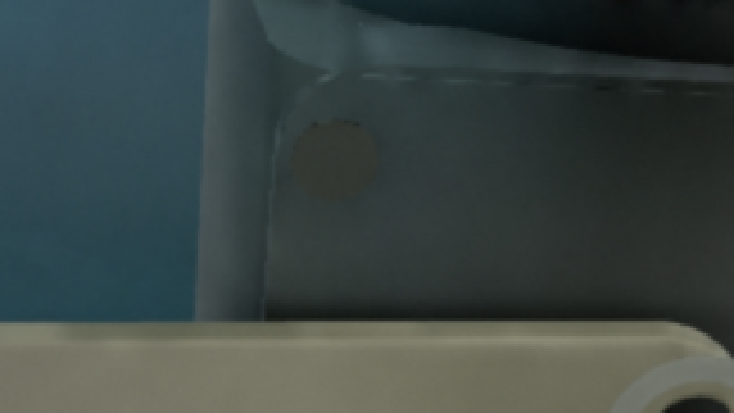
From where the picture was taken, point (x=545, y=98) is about 117 millimetres away.
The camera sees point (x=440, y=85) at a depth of 116 millimetres.
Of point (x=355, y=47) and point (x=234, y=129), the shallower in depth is point (x=355, y=47).
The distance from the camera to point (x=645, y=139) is 119 millimetres.
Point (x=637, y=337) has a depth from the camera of 99 millimetres.
